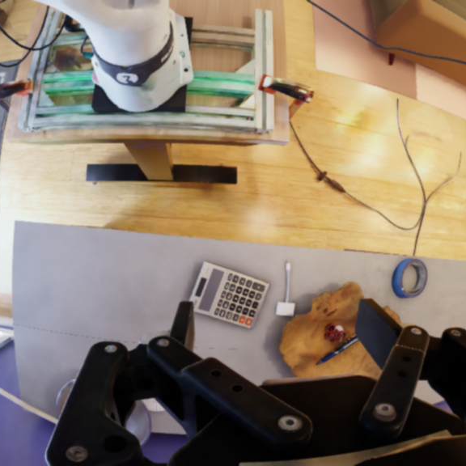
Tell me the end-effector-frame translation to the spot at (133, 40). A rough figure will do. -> left by 0.13 meters, up by 0.23 meters, forward by 0.20 meters
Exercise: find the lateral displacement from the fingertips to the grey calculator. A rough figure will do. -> left by 0.01 meters
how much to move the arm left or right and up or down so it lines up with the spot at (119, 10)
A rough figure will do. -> left by 0.14 meters, up by 0.25 meters
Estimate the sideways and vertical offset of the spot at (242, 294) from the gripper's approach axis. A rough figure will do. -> right by 0.01 meters, down by 0.17 meters
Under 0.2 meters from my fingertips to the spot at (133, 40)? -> no
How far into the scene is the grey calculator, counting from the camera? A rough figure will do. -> 0.60 meters
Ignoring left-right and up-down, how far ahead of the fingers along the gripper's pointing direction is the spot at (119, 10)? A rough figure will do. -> 0.16 meters
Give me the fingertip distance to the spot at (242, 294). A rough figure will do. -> 0.44 meters
